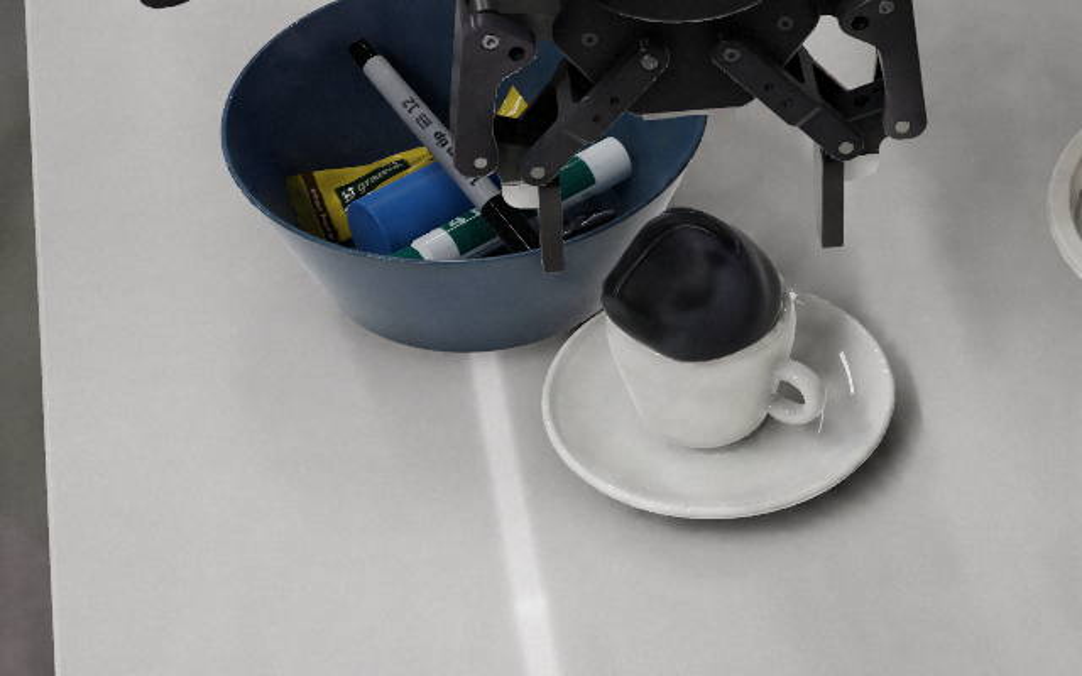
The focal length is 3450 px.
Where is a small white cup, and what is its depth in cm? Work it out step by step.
Location: (680, 392)
Edges: (629, 390), (790, 349)
Span in the image = √((790 − 629)² + (390 − 349)²) = 166 px
Actual span ≈ 5.6 cm
Distance = focal length × actual span / span in the image = 3450 × 5.6 / 166 = 116.4 cm
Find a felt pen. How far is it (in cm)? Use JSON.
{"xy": [484, 190], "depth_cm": 125.7}
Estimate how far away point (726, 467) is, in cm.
118.0
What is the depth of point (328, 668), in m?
1.129
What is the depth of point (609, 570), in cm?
115.6
